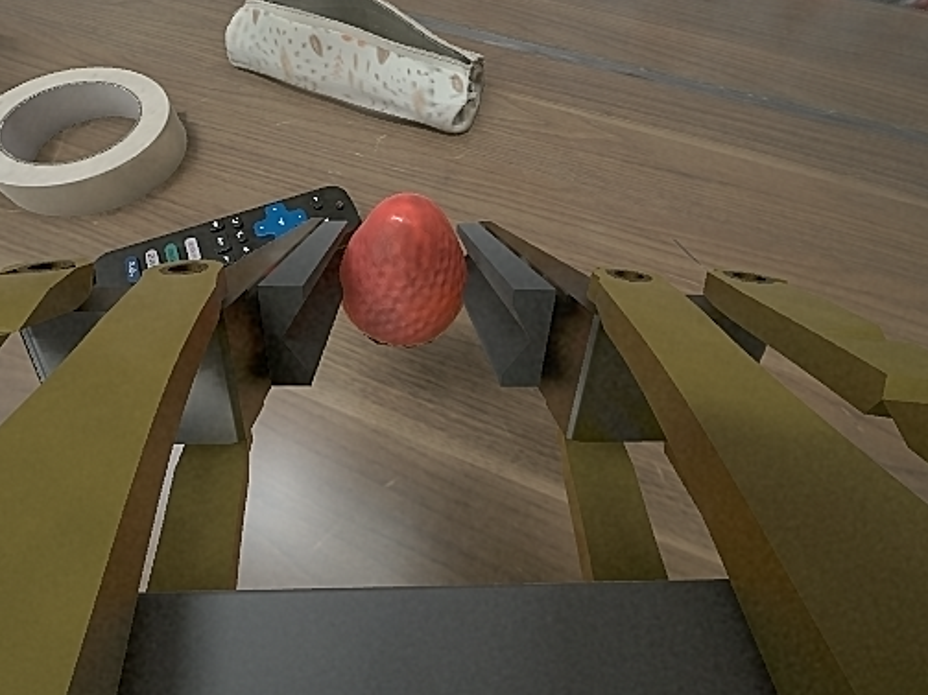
Operator: is the red strawberry over 51mm wide
Answer yes or no.
Robot: No.
Operator: The red strawberry or the cream tape roll, farther from camera?
Robot: The cream tape roll.
